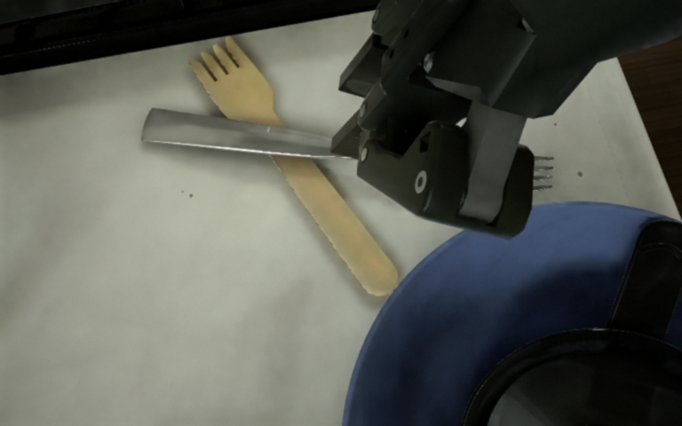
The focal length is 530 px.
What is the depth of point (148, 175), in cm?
26.7
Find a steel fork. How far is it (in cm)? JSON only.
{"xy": [260, 139], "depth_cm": 26.2}
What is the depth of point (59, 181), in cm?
26.7
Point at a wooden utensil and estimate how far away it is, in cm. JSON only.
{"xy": [364, 269], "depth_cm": 24.8}
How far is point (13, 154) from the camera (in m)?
0.272
